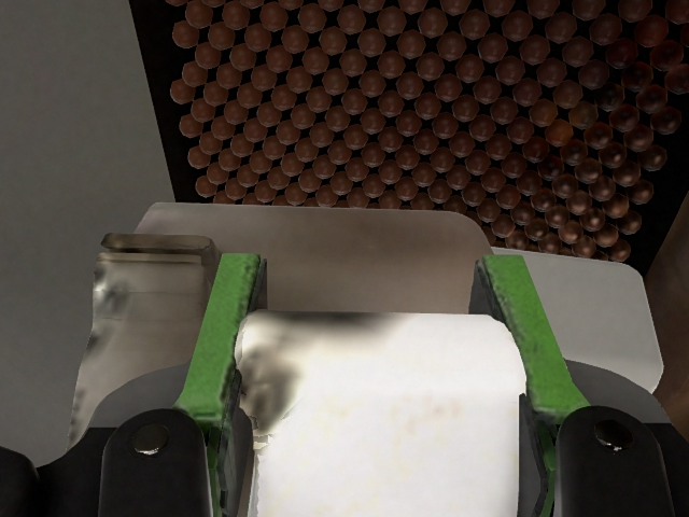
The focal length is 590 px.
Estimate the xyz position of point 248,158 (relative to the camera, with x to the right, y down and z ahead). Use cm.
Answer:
(-7.8, -8.1, 48.2)

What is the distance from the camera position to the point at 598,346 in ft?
0.591

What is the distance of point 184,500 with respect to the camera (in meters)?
0.065

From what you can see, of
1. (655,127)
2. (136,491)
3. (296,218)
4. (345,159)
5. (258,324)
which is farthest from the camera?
(345,159)

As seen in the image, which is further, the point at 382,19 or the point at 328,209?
the point at 382,19

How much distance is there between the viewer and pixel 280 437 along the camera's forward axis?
0.081 m

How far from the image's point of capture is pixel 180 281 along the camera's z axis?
0.131m

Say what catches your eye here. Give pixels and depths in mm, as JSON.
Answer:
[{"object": "brown bead mat", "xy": [340, 120], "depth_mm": 425}]

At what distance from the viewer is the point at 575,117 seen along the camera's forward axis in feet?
1.287

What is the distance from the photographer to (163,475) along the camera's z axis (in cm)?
6.7

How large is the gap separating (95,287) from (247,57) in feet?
1.020

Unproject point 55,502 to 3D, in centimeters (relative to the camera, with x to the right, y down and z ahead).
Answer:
(-3.4, 2.9, 7.1)

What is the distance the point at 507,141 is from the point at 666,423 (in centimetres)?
36.1

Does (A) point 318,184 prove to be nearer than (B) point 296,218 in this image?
No

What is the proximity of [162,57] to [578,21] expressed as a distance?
284mm

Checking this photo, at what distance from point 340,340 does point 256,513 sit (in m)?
0.026

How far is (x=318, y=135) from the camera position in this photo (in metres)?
0.437

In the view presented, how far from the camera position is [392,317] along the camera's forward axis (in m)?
0.094
